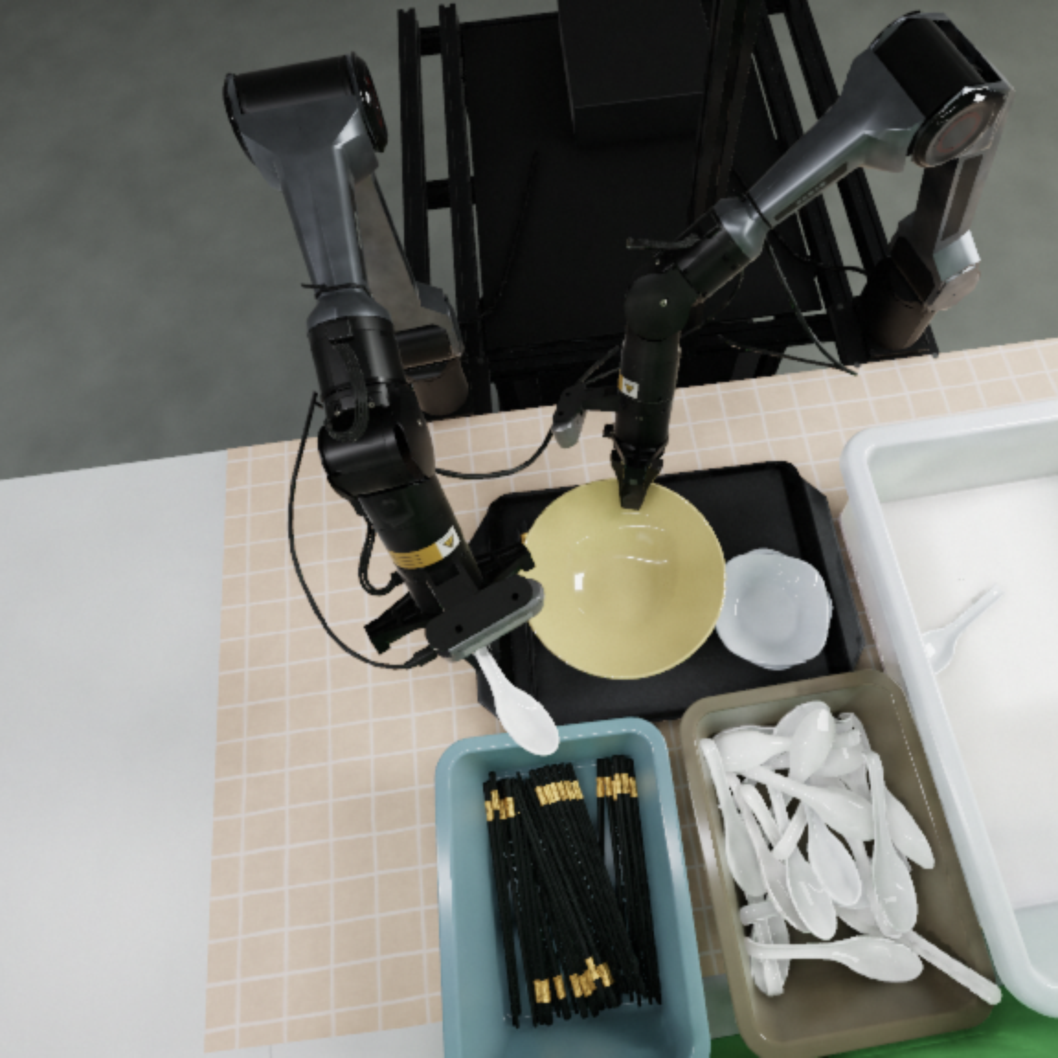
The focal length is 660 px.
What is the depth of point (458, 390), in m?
0.823
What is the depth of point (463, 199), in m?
1.003
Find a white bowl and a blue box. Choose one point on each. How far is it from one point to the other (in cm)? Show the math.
White bowl: at (785, 594), depth ≈ 75.3 cm
Blue box: at (463, 765), depth ≈ 65.2 cm
Difference across the image ≈ 38.4 cm
Depth difference = 75.3 − 65.2 = 10.1 cm
Distance = √(difference across the image² + depth difference²) = √(38.4² + 10.1²) = 39.7 cm
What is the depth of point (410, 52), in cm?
111.1
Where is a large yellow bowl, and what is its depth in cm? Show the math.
Location: (603, 601)
Opposite edges: (602, 479), (646, 677)
Apparent size = √((646 − 602)² + (677 − 479)²) = 203 px
Real size ≈ 21.9 cm
Distance = focal length × real size ÷ apparent size = 660 × 21.9 ÷ 203 = 71.2 cm
